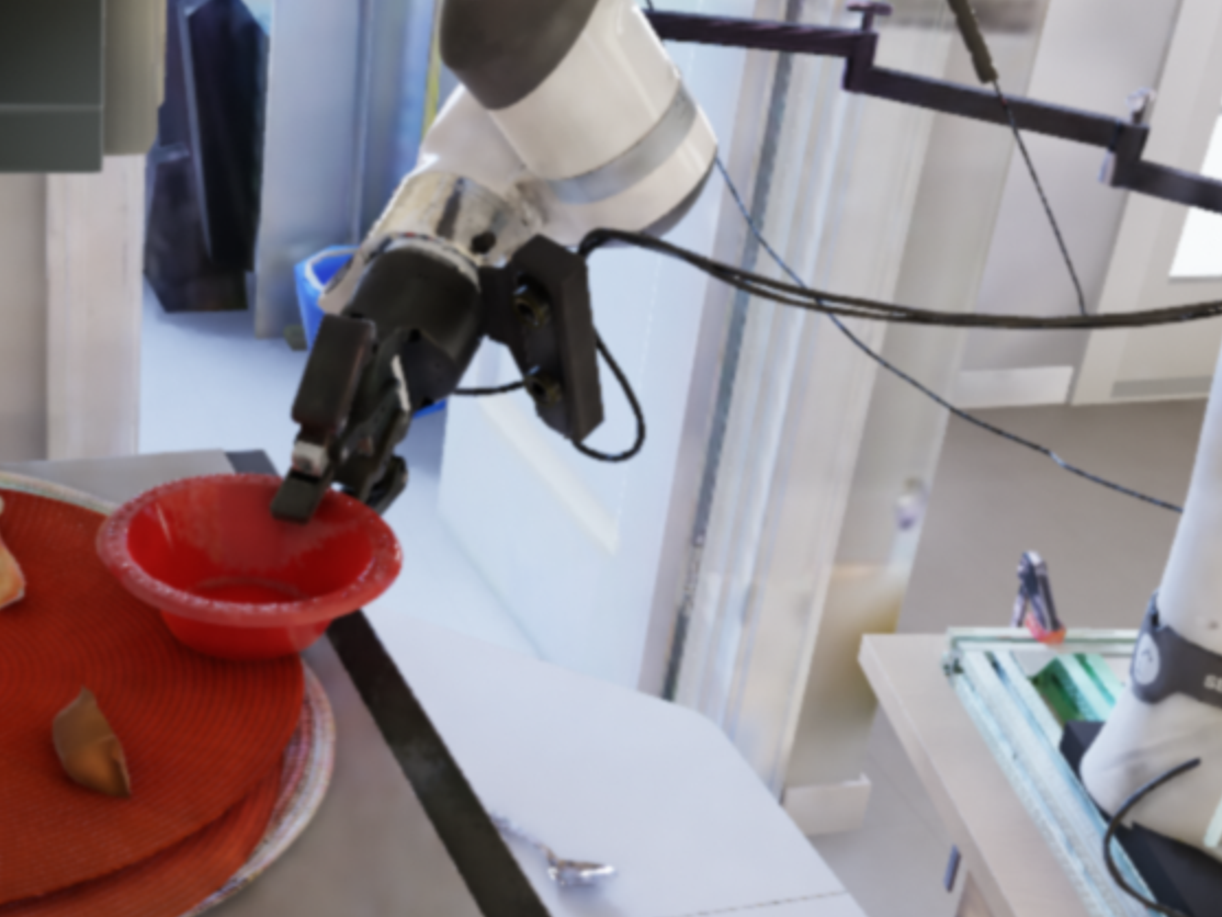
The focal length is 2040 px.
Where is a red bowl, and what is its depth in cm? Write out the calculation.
Location: (216, 586)
Edges: (108, 567), (401, 567)
Size in pixels = 401 - 108 = 293 px
Real size ≈ 14.2 cm
Distance = focal length * real size / size in pixels = 2040 * 14.2 / 293 = 98.9 cm
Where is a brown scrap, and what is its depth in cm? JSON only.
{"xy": [97, 751], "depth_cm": 89.5}
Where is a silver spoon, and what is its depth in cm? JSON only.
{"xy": [567, 869], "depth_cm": 139.7}
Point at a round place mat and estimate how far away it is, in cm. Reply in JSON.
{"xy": [299, 746], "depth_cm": 95.3}
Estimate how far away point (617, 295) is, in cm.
266.8
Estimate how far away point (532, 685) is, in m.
1.600
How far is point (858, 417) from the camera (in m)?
2.356
